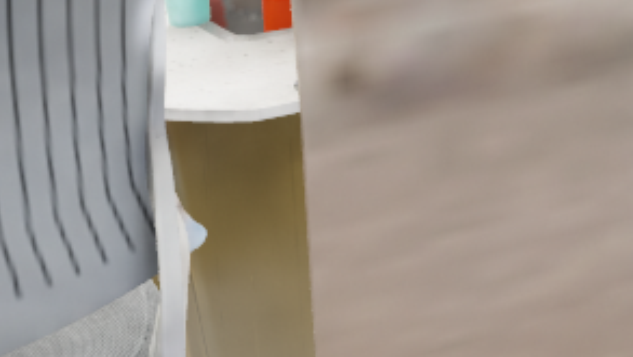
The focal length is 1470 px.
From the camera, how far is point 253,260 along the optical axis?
1283mm

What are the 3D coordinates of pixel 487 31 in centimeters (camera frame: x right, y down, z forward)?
(13.3, -11.5, 115.9)

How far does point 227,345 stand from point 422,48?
0.402m

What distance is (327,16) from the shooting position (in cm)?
109.4

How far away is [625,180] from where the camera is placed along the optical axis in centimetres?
126.7

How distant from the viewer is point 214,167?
1.328 metres

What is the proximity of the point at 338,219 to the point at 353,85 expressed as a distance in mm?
108

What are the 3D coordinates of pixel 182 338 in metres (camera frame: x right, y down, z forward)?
(-0.084, 0.100, 0.918)

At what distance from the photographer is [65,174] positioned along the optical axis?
885 millimetres

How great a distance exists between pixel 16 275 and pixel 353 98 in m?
0.354

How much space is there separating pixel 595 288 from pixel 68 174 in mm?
571

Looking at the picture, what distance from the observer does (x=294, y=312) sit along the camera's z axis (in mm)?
1217

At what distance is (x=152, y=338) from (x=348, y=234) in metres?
0.254

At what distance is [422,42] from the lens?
113.7cm

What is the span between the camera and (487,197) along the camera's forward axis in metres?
1.210

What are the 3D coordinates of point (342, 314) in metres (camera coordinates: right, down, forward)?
(0.021, 0.109, 1.184)

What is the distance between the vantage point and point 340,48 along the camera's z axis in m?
1.107
